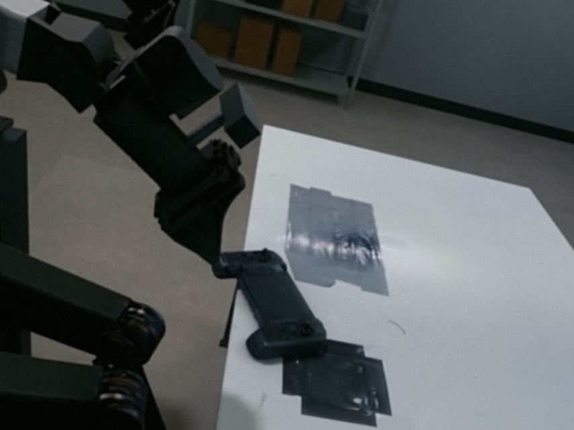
From this vantage point, how far off is the black controller at (279, 328)? I need it in cm. Tell me briefly.
Answer:
78.2 cm from the camera.
Hey, which is nearer the camera, the surface at (348, 232) or the surface at (73, 218)? Tell me briefly.
Answer:
Closer: the surface at (348, 232)
I'd like the distance from the camera to the surface at (11, 245). I need it in cm. Answer in a sentence.
Answer:
The surface at (11, 245) sits about 119.3 cm away.
How far away from the viewer does the surface at (84, 264) sit? I need it in cm. Tell me briefly.
Answer:
198.6 cm.
Which is closer to the camera if you compare the surface at (27, 373) and the surface at (96, 180)? Tell me briefly.
Answer:
Looks like the surface at (27, 373).
From this vantage point, how far off is the surface at (193, 136)? I need it in cm. Tell me briefly.
Answer:
55.9 cm, roughly.
Calculate the distance from the surface at (11, 245) to the surface at (27, 373). I need it in cm. Answer in a sentence.
Answer:
The distance is about 40.0 cm.
